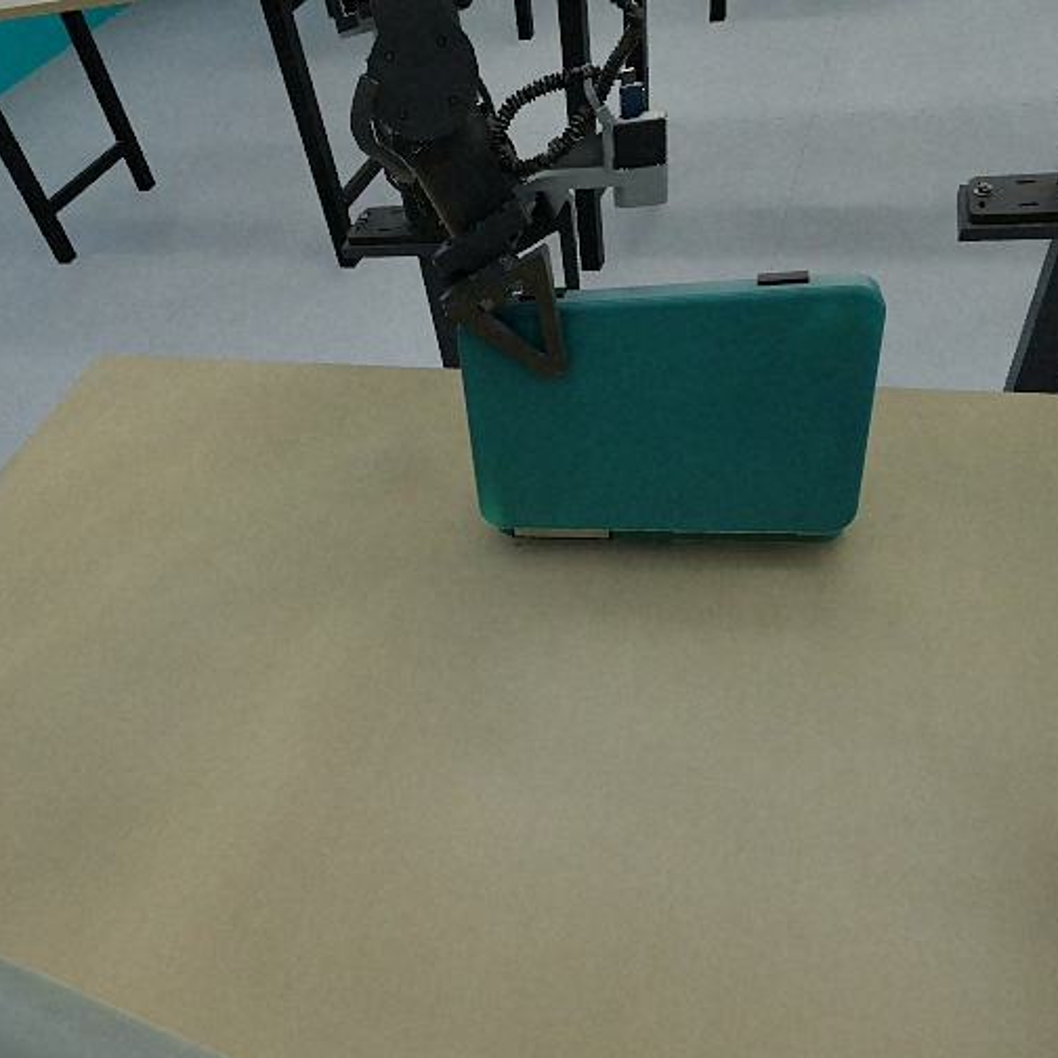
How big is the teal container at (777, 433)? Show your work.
Real size ~ 24.7 cm
Opposite edges: (466, 407), (873, 407)
Size in pixels = 873 - 466 = 407 px
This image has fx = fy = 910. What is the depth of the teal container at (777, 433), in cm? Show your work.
Depth = focal length * real size / size in pixels = 910 * 24.7 / 407 = 55.2 cm
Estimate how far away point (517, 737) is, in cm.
58.4
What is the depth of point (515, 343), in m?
0.562
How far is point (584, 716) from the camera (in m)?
0.584
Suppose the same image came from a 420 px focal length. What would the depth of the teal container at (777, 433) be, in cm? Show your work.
Depth = focal length * real size / size in pixels = 420 * 24.7 / 407 = 25.5 cm
